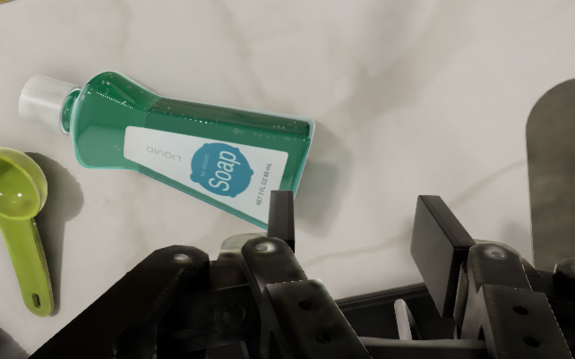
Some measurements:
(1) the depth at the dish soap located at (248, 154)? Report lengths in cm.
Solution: About 21.2 cm.
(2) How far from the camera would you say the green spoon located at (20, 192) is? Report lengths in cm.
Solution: About 27.1 cm.
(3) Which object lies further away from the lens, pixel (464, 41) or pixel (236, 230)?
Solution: Pixel (236, 230).
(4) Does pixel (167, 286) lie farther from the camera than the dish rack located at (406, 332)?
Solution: No.
